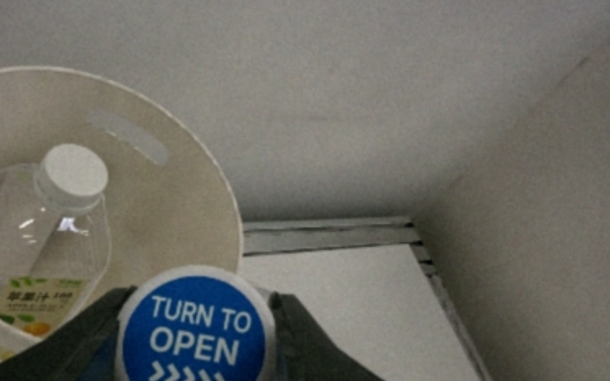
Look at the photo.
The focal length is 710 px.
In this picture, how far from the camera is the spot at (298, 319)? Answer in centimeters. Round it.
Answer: 13
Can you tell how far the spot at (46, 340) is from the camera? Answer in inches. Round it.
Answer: 4
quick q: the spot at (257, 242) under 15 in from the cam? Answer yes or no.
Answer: No
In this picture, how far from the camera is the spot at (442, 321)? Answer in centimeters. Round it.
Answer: 88
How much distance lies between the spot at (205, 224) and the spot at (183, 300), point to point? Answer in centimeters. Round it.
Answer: 35
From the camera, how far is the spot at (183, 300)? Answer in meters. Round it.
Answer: 0.12
